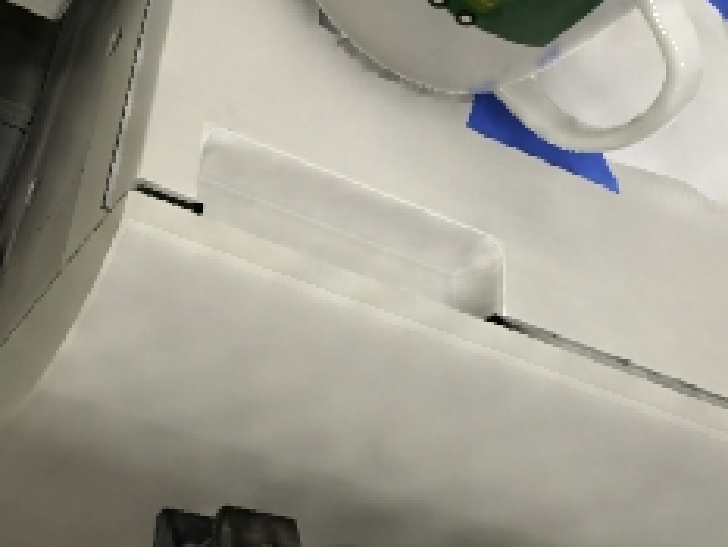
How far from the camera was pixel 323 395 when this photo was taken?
13.21 inches

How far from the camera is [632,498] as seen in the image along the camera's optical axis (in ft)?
1.272

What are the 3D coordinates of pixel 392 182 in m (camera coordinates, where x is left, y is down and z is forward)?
(-0.008, -0.029, 0.352)

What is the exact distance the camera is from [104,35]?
1.377 ft

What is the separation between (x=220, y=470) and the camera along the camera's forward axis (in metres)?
0.362

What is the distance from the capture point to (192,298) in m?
0.308

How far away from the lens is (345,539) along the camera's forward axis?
412mm

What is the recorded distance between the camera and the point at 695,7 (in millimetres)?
498

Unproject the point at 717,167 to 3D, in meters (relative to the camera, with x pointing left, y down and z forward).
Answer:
(-0.137, -0.043, 0.450)

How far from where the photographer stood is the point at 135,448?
1.153 feet

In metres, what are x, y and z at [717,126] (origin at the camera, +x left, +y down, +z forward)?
(-0.141, -0.060, 0.463)

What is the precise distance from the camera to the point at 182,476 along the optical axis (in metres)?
0.370
